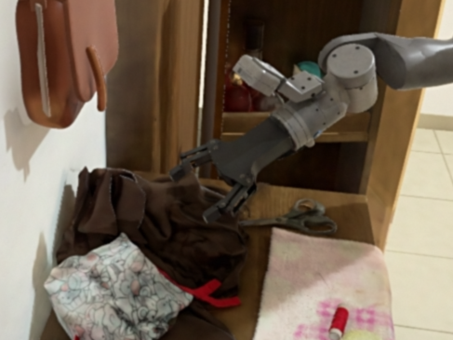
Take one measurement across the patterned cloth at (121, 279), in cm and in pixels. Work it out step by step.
Real span ≈ 13.4 cm
Edge pixels: (101, 247), (158, 338)
Span in pixels = √((158 − 101)² + (338 − 247)²) = 107 px
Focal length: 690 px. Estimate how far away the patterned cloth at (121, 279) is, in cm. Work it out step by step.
Distance = focal length × real span ÷ span in pixels = 690 × 13.4 ÷ 107 = 86.4 cm
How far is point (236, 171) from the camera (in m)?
0.858
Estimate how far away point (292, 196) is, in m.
1.160
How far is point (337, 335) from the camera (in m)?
0.881
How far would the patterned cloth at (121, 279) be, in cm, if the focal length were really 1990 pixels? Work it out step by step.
Distance = focal length × real span ÷ span in pixels = 1990 × 13.4 ÷ 107 = 249.2 cm
